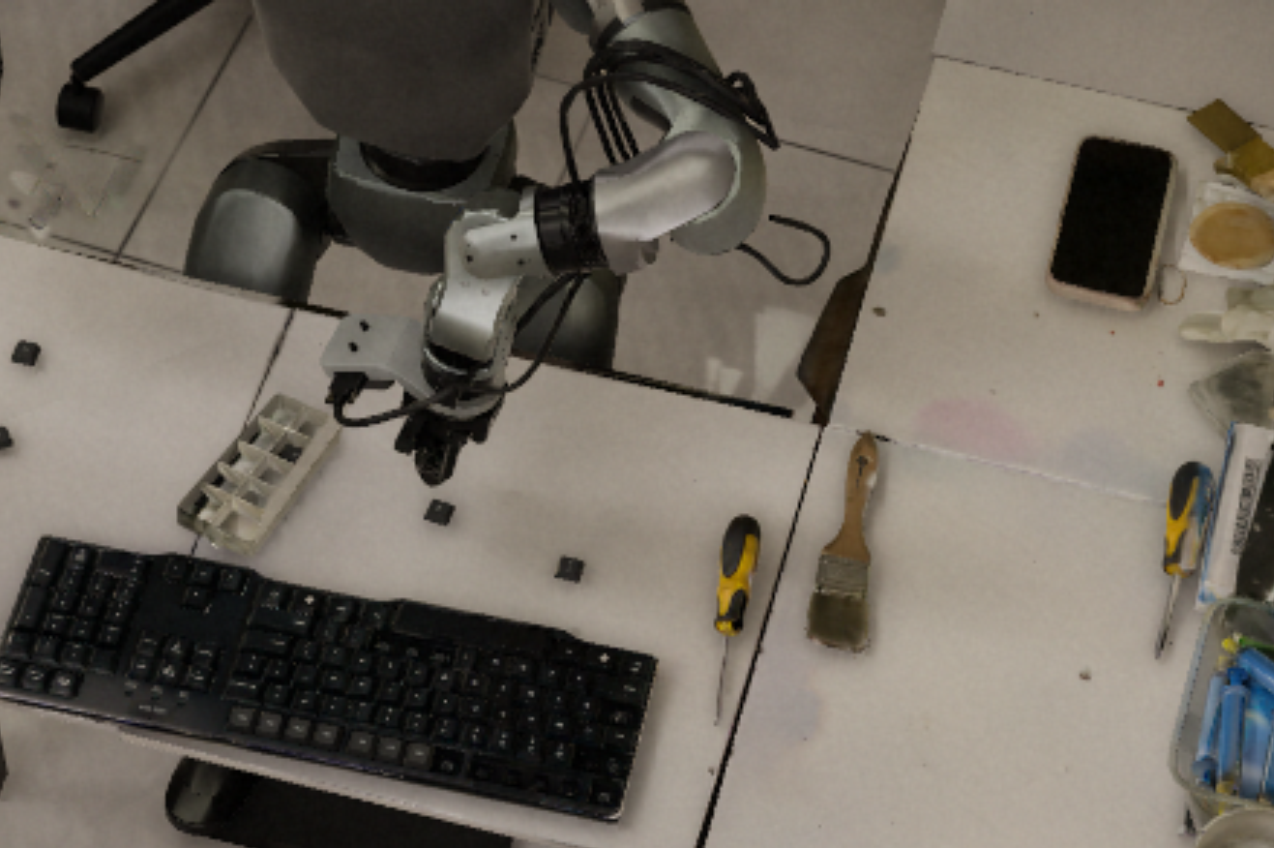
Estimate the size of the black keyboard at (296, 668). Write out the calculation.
Real span ≈ 43.5 cm
Opposite edges: (11, 611), (640, 737)
Span in the image = √((640 - 11)² + (737 - 611)²) = 641 px
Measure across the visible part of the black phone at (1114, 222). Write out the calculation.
Real span ≈ 8.0 cm
Opposite edges: (1059, 210), (1163, 233)
Span in the image = √((1163 - 1059)² + (233 - 210)²) = 107 px
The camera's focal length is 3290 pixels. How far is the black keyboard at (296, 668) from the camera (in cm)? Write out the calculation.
Depth = focal length · real span / span in the image = 3290 · 43.5 / 641 = 223.3 cm
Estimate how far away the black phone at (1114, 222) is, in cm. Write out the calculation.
Depth = focal length · real span / span in the image = 3290 · 8.0 / 107 = 246.0 cm
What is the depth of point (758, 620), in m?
2.278
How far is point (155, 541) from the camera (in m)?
2.290
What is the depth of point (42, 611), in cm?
223.0
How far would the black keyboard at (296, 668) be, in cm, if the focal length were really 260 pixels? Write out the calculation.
Depth = focal length · real span / span in the image = 260 · 43.5 / 641 = 17.6 cm
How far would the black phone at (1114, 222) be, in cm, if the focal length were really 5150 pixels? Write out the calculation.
Depth = focal length · real span / span in the image = 5150 · 8.0 / 107 = 385.0 cm
